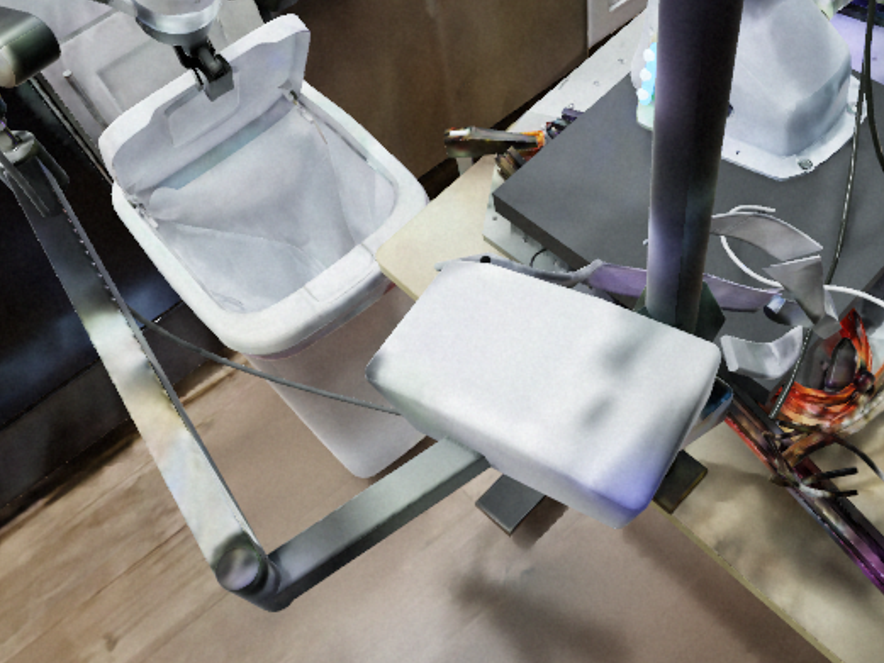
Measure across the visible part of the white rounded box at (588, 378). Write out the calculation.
Real size ≈ 16.9 cm
Opposite edges: (420, 295), (702, 435)
Size in pixels = √((702 - 420)² + (435 - 295)²) = 315 px
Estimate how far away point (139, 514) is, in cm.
152.9
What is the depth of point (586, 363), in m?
0.41
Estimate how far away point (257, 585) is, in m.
0.41
